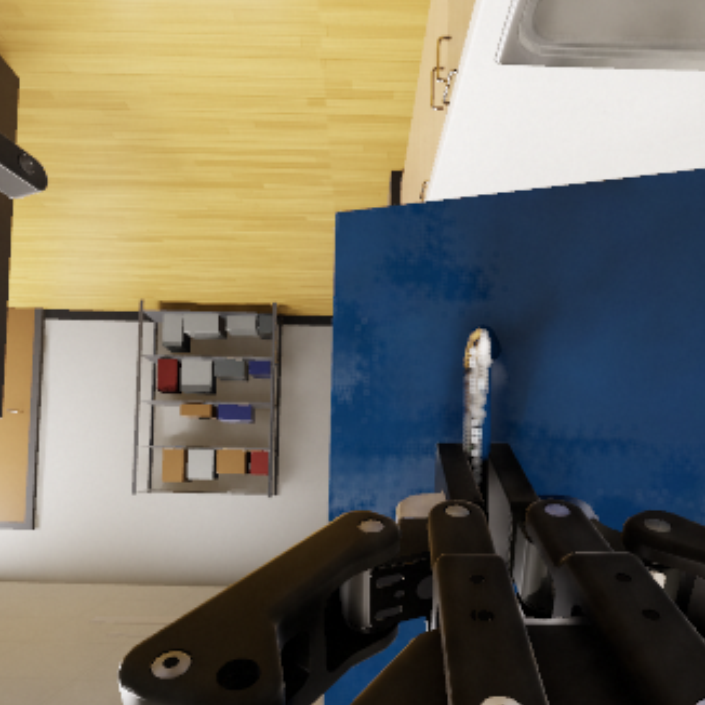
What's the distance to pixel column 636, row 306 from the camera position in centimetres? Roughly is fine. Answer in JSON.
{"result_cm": 18}
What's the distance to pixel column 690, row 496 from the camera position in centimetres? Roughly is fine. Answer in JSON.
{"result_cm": 16}
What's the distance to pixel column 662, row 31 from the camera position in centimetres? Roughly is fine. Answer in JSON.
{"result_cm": 100}
